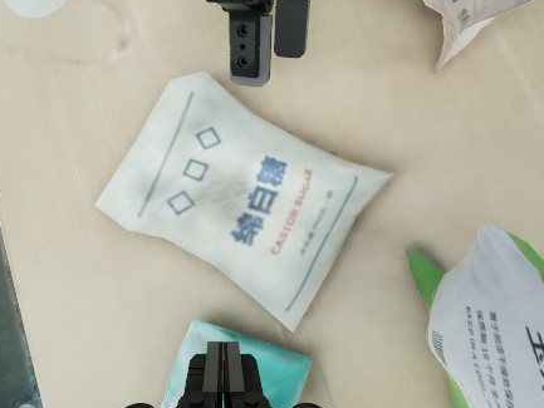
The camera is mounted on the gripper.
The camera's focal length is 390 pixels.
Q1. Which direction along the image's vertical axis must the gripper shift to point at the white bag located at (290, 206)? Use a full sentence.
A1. To line up on the white bag located at (290, 206), the camera view shows the gripper should go up.

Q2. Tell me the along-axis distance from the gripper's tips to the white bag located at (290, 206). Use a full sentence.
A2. Looking down the gripper's axis, the fingertips are behind the white bag located at (290, 206) by 4.8 inches.

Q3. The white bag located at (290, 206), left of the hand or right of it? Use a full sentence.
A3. For alignment with the white bag located at (290, 206), the direction of travel is right.

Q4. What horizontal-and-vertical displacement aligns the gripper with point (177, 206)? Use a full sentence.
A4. Lining the jaws up with point (177, 206) requires a translation of 1.3 inches to the left and 1.9 inches up.

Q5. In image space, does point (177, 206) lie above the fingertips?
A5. Yes.

